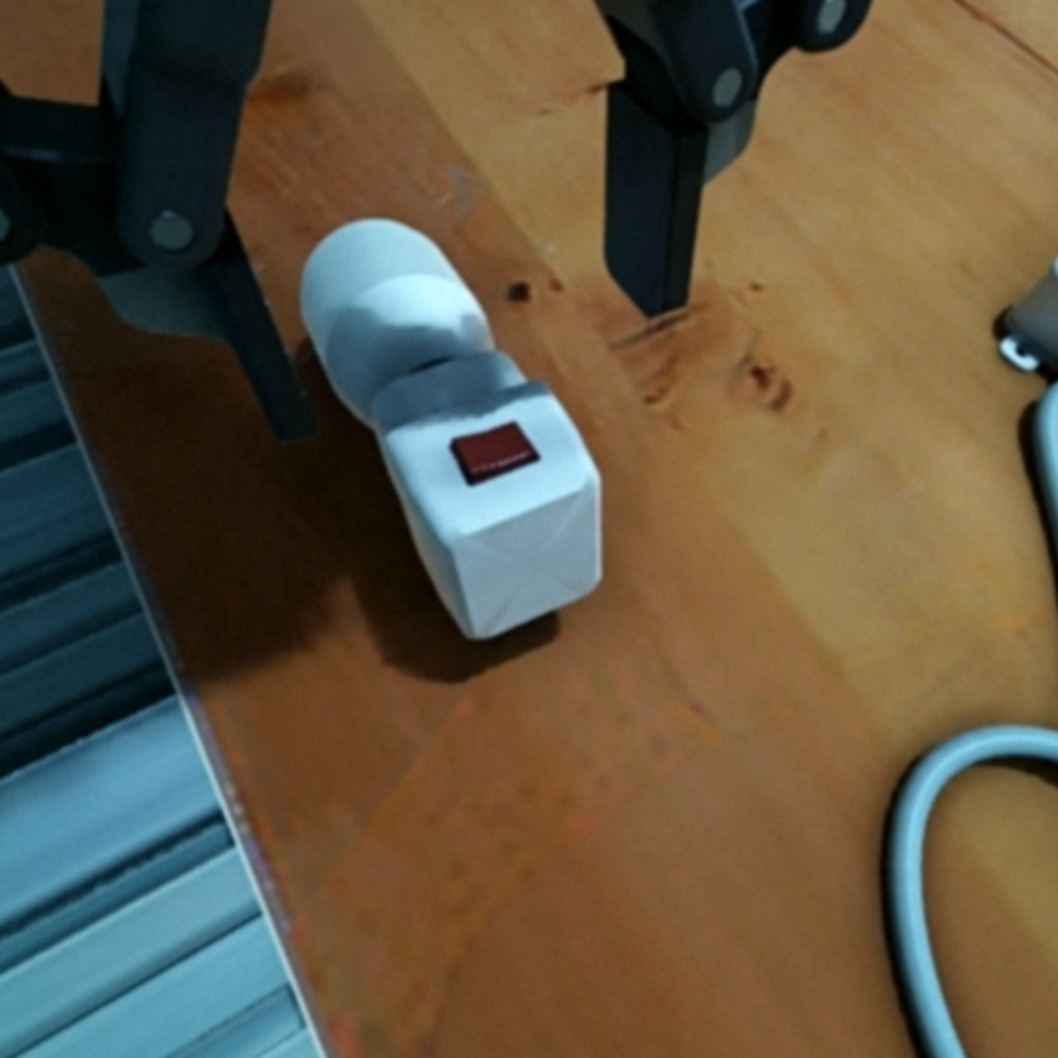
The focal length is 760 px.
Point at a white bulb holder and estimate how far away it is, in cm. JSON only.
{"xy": [498, 492], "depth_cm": 15.5}
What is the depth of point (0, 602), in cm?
22.6
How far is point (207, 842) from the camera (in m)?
0.204
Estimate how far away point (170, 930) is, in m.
0.184
